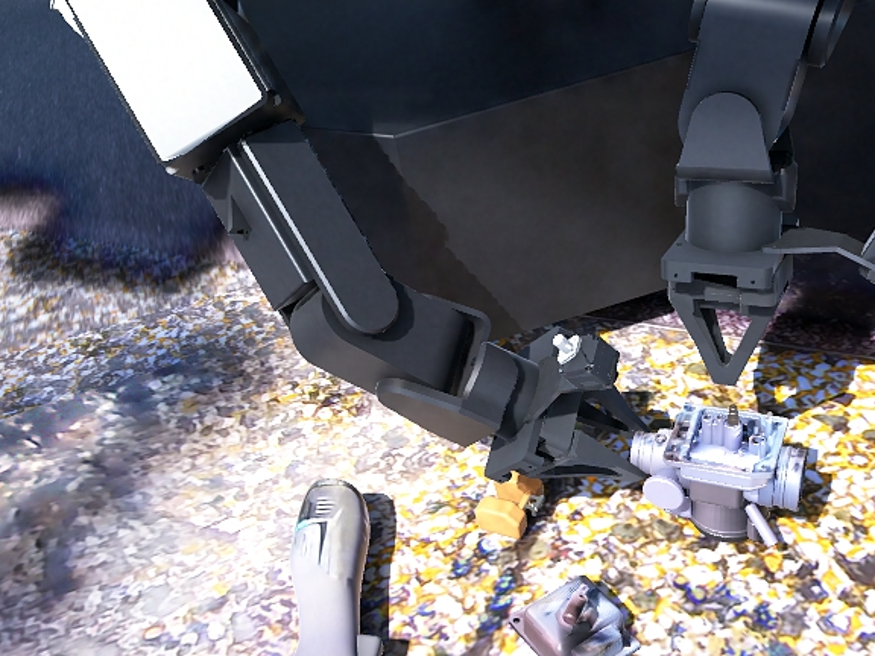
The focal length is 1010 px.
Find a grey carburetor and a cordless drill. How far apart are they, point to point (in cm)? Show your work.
Grey carburetor: at (707, 482), depth: about 65.7 cm
Cordless drill: at (322, 555), depth: about 69.1 cm
Gap in the image plane: about 25.8 cm
Depth gap = 69.1 - 65.7 = 3.4 cm
Distance = sqrt(gap in the image plane^2 + depth gap^2) = sqrt(25.8^2 + 3.4^2) = 26.0 cm
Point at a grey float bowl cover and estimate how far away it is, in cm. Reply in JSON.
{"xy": [549, 624], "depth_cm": 63.9}
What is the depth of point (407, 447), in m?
0.83
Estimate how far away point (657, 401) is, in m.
0.82
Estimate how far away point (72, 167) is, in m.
1.44
